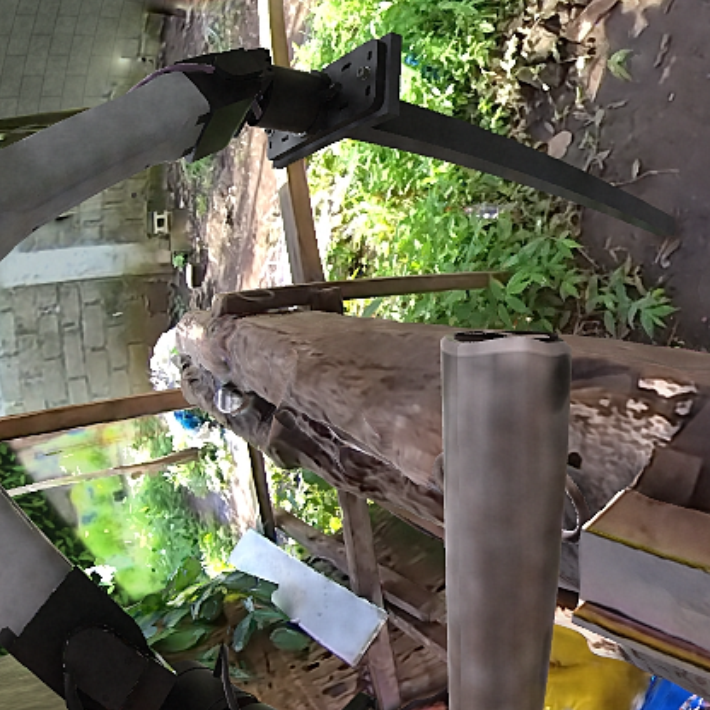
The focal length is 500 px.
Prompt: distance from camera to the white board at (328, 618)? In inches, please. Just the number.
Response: 33.9

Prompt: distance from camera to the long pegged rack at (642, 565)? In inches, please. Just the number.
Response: 7.4

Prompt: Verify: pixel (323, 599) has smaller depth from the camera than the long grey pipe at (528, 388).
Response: no

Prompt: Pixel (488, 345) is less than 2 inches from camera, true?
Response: no

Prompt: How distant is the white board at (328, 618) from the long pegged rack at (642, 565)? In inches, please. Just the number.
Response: 31.6

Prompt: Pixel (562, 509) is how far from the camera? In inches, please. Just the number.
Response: 3.8

